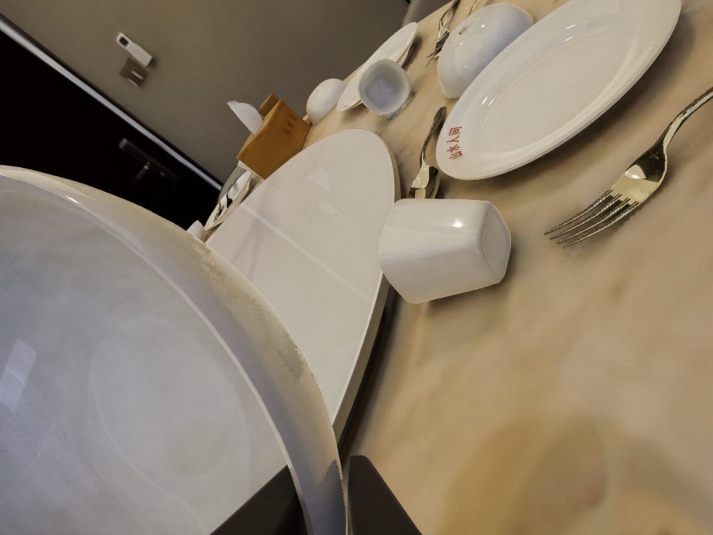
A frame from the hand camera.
<question>the camera and the tissue box located at (266, 125) less than 220 cm apart? (Y/N)</question>
<answer>Y.</answer>
<question>Which is nearest the camera out of the silver fork located at (633, 188) and the silver spoon located at (431, 180)?</question>
<answer>The silver fork.</answer>
<question>Need depth of the white cup located at (445, 258) from the camera.</question>
<answer>28.1 cm.</answer>
<question>How far does the camera sit from the white plate located at (617, 47)?</question>
<answer>34.1 cm.</answer>
<question>When you look at this picture and think about how far things are from the camera, which would you say is nearer, the spot at (378, 111) or the spot at (122, 401)?</question>
<answer>The spot at (122, 401).</answer>
<question>Estimate the true distance between the silver fork located at (633, 188) and the white plate located at (617, 47).</question>
<answer>14.9 cm.</answer>
<question>Which is farther away in this picture, the spot at (149, 371) or the spot at (173, 233)?</question>
<answer>The spot at (149, 371).</answer>
<question>Is the camera closer to the spot at (434, 206) than to the spot at (501, 391)? (Y/N)</question>
<answer>N.</answer>
